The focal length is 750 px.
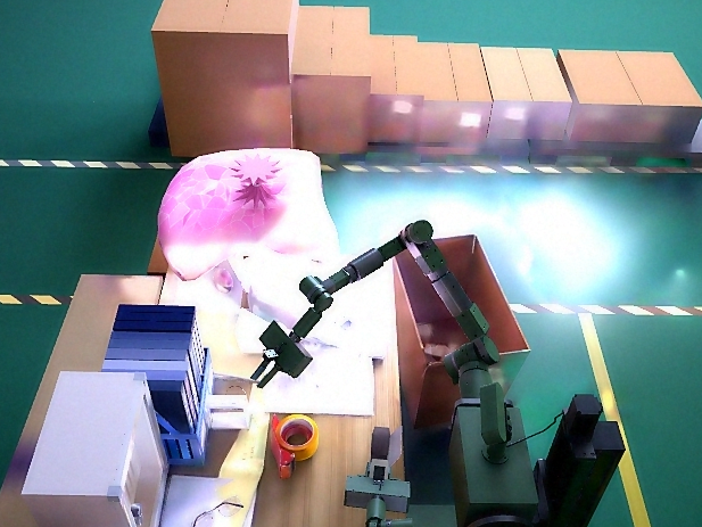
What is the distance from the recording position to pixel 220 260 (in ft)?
8.058

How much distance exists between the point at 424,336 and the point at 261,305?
1.006 m

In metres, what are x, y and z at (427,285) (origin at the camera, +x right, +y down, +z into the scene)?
(0.329, 0.093, 3.260)

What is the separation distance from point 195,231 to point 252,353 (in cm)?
47.5

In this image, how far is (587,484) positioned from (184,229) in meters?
1.434

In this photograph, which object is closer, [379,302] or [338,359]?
[338,359]

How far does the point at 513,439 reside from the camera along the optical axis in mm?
1876

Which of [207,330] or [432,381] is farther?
[432,381]

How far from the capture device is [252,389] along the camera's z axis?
2158 millimetres

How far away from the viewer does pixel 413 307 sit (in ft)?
10.951

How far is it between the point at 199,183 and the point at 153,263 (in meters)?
0.356

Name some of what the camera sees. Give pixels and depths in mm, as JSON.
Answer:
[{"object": "binder", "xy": [170, 405], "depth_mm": 1806}, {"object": "blue file holder", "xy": [199, 456], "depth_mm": 1953}, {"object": "long yellow paper", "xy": [240, 466], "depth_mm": 1978}, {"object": "pink bag", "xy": [237, 221], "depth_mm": 2487}, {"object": "grey case", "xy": [90, 468], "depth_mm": 1529}, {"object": "thin framed glasses", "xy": [225, 508], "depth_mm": 1885}]

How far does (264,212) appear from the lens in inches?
98.73

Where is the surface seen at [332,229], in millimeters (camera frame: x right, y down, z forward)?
(-62, -116, 2556)

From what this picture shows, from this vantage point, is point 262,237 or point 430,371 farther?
point 430,371

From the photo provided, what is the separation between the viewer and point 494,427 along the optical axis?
1682mm

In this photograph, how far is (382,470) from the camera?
183.4 centimetres

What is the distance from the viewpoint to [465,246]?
315.8cm
